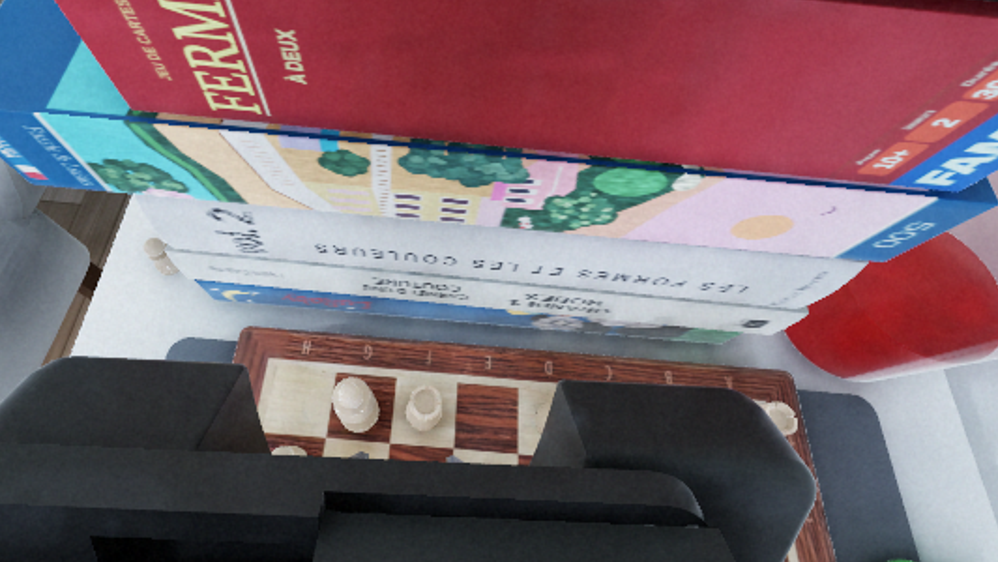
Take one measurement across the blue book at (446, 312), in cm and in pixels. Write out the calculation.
Real span ≈ 29.3 cm
Opposite edges: (204, 289), (728, 340)
Apparent span = √((728 - 204)² + (340 - 289)²) = 526 px
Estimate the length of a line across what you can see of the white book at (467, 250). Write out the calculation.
Real span ≈ 29.6 cm
Opposite edges: (150, 222), (842, 285)
Apparent span = √((842 - 150)² + (285 - 222)²) = 695 px
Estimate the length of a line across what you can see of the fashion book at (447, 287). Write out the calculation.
Real span ≈ 30.6 cm
Opposite edges: (172, 261), (797, 321)
Apparent span = √((797 - 172)² + (321 - 261)²) = 628 px
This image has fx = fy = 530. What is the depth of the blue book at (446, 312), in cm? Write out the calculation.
Distance from the camera = focal length · real span / apparent span = 530 · 29.3 / 526 = 29.5 cm
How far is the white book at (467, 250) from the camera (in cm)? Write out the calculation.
Distance from the camera = focal length · real span / apparent span = 530 · 29.6 / 695 = 22.6 cm
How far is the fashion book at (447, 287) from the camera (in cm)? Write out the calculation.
Distance from the camera = focal length · real span / apparent span = 530 · 30.6 / 628 = 25.8 cm
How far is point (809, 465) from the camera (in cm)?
25.5
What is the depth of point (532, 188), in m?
0.184
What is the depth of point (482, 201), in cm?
19.4
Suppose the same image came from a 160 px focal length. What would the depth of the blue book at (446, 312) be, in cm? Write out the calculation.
Distance from the camera = focal length · real span / apparent span = 160 · 29.3 / 526 = 8.9 cm
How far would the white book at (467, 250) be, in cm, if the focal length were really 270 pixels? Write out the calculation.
Distance from the camera = focal length · real span / apparent span = 270 · 29.6 / 695 = 11.5 cm
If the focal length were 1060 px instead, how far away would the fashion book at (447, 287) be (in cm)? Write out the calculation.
Distance from the camera = focal length · real span / apparent span = 1060 · 30.6 / 628 = 51.6 cm
